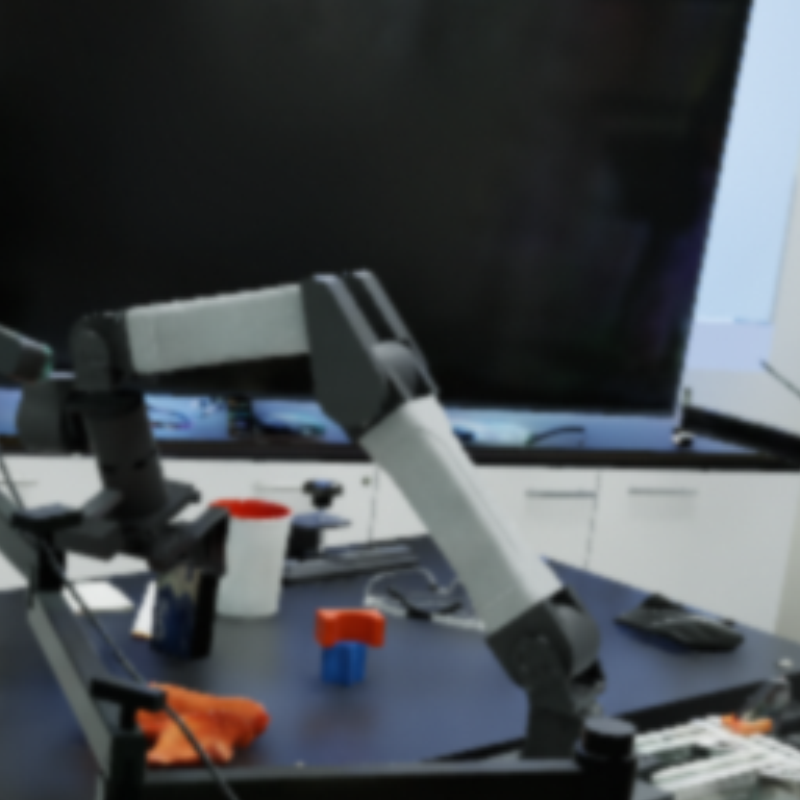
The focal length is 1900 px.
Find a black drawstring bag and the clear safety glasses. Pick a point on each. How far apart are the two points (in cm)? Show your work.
Black drawstring bag: at (685, 632), depth ≈ 202.2 cm
Clear safety glasses: at (410, 589), depth ≈ 210.6 cm
Gap in the image plane ≈ 29.3 cm
Depth gap = 210.6 - 202.2 = 8.4 cm
Distance = sqrt(gap in the image plane^2 + depth gap^2) = sqrt(29.3^2 + 8.4^2) = 30.5 cm
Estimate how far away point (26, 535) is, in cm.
131.8
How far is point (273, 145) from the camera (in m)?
3.397
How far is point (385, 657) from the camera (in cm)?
191.4
